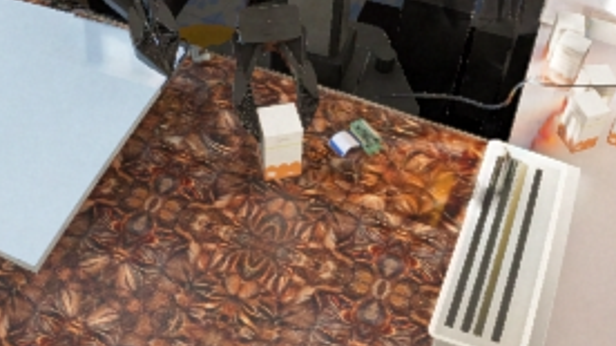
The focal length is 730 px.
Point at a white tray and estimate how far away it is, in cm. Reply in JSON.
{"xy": [539, 231], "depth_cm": 100.0}
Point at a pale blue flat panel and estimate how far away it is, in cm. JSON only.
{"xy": [10, 121], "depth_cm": 91.4}
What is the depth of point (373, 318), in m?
0.89
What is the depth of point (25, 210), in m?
0.82
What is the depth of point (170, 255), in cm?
90.9
